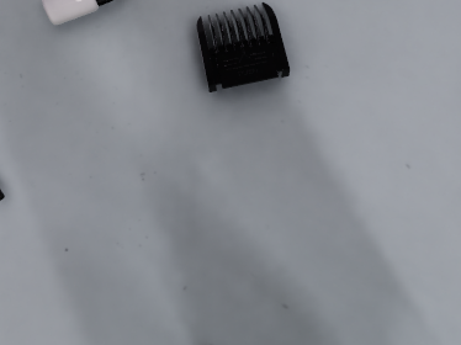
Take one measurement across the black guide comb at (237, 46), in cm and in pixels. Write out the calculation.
Actual span ≈ 4.6 cm
Endpoints: (202, 54), (282, 38)
Span in the image = sqrt((282 - 202)^2 + (54 - 38)^2) = 82 px
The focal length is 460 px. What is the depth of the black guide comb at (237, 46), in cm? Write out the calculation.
Depth = focal length * actual span / span in the image = 460 * 4.6 / 82 = 25.8 cm
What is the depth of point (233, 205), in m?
0.244
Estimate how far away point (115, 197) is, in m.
0.256
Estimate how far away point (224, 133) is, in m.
0.259
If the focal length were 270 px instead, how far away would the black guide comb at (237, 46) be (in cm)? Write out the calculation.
Depth = focal length * actual span / span in the image = 270 * 4.6 / 82 = 15.1 cm
